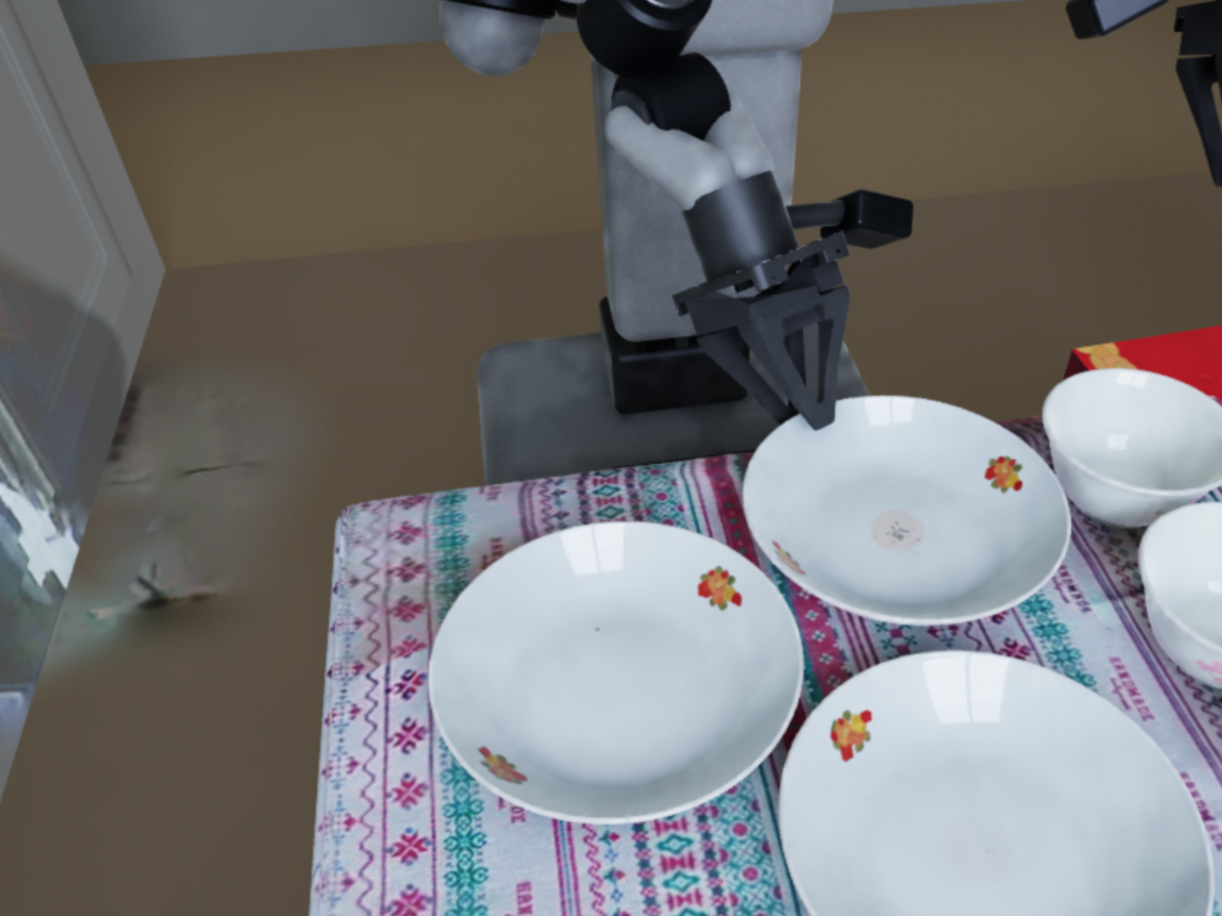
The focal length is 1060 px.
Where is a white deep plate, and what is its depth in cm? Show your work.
Position in the image: (853, 494)
Edges: (743, 483), (1069, 537)
Size in the image = √((1069 - 743)² + (537 - 483)²) = 330 px
Physical size ≈ 17.7 cm
Depth = focal length · physical size / size in the image = 1060 · 17.7 / 330 = 56.9 cm
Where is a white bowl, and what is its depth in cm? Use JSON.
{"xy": [1114, 428], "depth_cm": 64.3}
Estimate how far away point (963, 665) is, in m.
0.509
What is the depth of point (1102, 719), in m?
0.488
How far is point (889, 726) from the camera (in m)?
0.503
